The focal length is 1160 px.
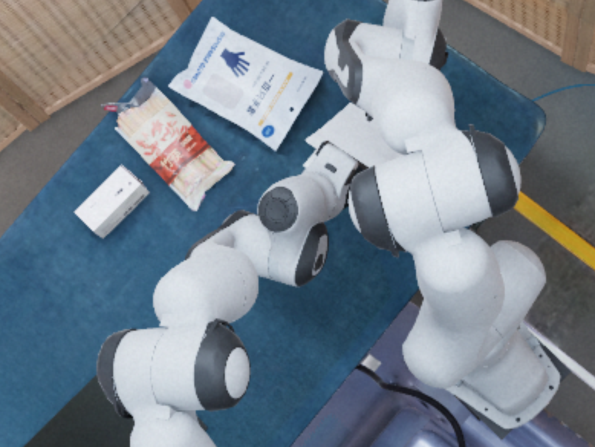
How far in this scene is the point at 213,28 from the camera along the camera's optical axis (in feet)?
7.40

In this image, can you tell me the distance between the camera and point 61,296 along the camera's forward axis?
7.315 feet

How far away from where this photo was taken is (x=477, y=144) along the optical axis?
4.773 feet

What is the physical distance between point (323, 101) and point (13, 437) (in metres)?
0.87

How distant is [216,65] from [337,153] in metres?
0.42

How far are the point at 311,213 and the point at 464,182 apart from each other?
1.429ft

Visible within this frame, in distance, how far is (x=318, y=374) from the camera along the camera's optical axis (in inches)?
83.12

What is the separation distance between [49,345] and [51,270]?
14.8 cm

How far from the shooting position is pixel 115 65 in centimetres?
309.8

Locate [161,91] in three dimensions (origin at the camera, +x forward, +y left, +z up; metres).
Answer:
(2.307, 0.273, 0.265)

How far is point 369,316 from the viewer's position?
2124 mm

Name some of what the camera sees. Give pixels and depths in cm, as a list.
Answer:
- small white box (98, 204): 219.8 cm

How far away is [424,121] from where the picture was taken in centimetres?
148.0

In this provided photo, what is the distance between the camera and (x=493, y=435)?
2381 mm

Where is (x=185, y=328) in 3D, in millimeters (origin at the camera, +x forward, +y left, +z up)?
(1553, 150, -141)
